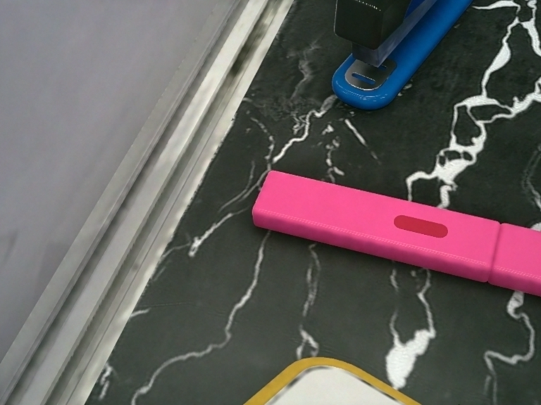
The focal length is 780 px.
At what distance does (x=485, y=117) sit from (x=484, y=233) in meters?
0.078

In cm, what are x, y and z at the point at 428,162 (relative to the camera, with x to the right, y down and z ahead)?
(7.2, -1.9, 35.6)

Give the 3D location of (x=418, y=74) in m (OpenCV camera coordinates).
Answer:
(0.074, -0.064, 0.390)

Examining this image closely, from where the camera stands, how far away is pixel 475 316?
0.308 meters

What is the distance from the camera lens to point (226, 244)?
0.336m

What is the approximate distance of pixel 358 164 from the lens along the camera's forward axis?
35.8 centimetres

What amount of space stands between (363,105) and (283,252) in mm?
89

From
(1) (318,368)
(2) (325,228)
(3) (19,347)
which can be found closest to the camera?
(1) (318,368)

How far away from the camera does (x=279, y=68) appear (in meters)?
0.400

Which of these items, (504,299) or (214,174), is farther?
(214,174)

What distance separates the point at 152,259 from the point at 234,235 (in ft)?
0.131

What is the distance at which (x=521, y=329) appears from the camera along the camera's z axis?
0.303 metres

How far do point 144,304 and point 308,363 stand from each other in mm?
88

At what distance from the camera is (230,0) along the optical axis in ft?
1.645

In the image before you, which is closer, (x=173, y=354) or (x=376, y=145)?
(x=173, y=354)

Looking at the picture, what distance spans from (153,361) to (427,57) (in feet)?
0.678

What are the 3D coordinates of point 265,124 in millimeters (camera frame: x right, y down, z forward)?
(-2, -38, 377)

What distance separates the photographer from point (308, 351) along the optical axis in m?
0.303

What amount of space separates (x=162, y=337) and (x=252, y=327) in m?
0.036

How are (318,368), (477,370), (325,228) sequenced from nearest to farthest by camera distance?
(318,368) < (477,370) < (325,228)

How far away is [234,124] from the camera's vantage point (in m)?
0.379

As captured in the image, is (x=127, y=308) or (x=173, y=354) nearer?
(x=173, y=354)

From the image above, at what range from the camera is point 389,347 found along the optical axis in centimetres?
30.2
